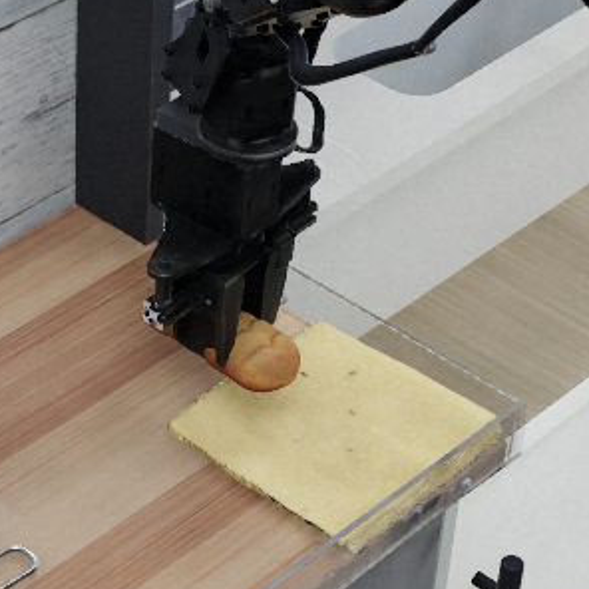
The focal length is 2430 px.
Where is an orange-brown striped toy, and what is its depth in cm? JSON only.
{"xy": [267, 367], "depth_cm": 99.0}
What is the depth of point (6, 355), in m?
1.070
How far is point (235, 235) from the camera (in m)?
0.960
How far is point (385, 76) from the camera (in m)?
1.336
